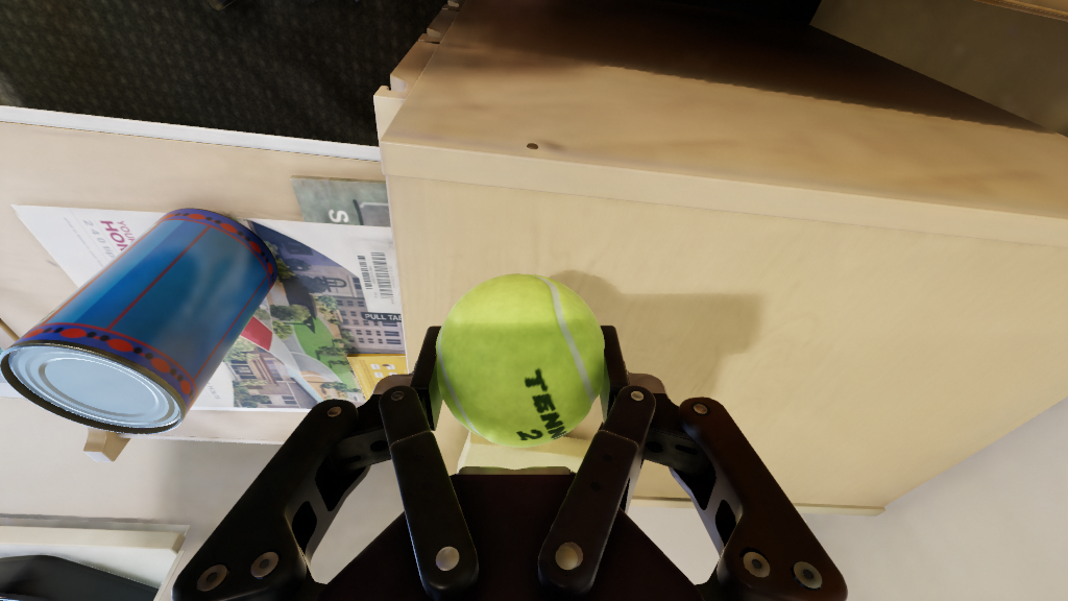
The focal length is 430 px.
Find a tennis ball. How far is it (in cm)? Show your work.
Location: (533, 349)
Opposite edges: (520, 273), (520, 447)
Size in the image = 447 − 273 = 174 px
Actual size ≈ 6.1 cm
Distance = focal length × actual size ÷ size in the image = 430 × 6.1 ÷ 174 = 15.1 cm
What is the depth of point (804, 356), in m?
0.323
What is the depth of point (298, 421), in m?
0.440
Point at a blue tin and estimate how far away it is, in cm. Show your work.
Location: (118, 318)
Opposite edges: (99, 270), (202, 390)
Size in the image = √((202 − 99)² + (390 − 270)²) = 158 px
Actual size ≈ 7.8 cm
Distance = focal length × actual size ÷ size in the image = 430 × 7.8 ÷ 158 = 21.2 cm
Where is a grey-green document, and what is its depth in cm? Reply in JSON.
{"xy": [369, 199], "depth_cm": 26.6}
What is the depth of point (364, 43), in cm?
82.5
